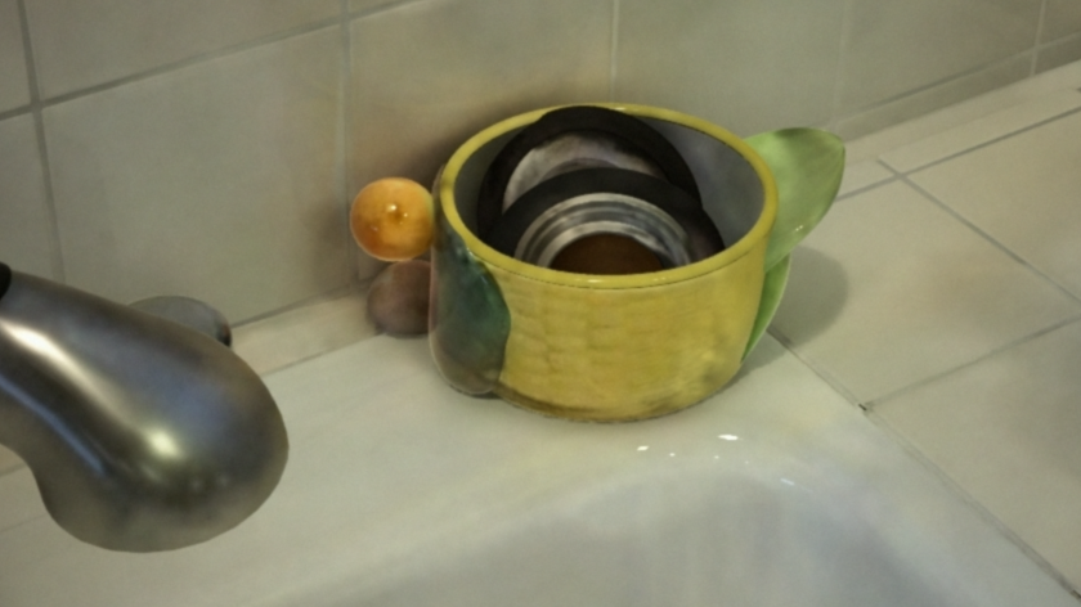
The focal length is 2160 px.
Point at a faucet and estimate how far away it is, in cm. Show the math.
Pixel: (32, 372)
Edge pixels: (56, 521), (130, 306)
Apparent size = √((130 − 56)² + (521 − 306)²) = 227 px
Real size ≈ 4.9 cm
Distance from the camera = focal length × real size ÷ apparent size = 2160 × 4.9 ÷ 227 = 46.6 cm
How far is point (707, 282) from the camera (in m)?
0.71
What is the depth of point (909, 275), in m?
0.83
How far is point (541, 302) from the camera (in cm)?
70.8
